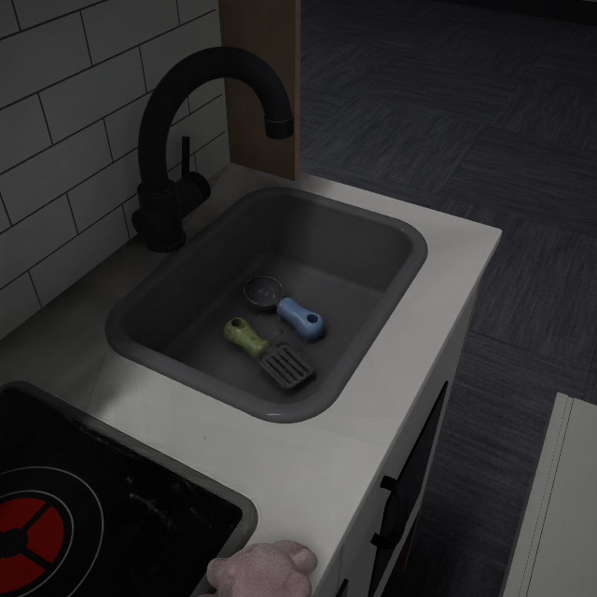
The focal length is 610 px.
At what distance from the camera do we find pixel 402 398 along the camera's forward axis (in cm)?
38.7

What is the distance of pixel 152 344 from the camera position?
48.0cm

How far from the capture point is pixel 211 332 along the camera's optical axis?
1.700 feet

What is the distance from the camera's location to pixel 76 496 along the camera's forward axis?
330 millimetres

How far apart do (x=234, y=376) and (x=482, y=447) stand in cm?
77.5

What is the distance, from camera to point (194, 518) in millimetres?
321

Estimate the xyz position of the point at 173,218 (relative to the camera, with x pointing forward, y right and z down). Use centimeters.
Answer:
(48.5, -9.9, -6.3)

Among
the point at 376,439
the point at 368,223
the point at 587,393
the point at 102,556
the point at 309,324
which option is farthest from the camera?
the point at 587,393

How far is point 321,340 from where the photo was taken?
0.511 m

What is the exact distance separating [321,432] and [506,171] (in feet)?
5.550

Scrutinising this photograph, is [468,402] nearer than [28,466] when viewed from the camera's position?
No

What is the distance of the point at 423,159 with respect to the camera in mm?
1922

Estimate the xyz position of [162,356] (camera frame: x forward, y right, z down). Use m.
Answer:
(0.405, -0.090, 0.039)

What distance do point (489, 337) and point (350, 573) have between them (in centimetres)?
98.6

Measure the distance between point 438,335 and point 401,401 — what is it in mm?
68

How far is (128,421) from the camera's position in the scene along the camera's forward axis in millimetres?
372

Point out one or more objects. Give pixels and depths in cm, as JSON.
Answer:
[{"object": "blue handled spoon", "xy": [270, 290], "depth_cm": 54.8}, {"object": "green handled grey spatula", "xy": [265, 350], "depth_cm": 47.9}]

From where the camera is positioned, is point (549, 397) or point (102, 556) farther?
point (549, 397)
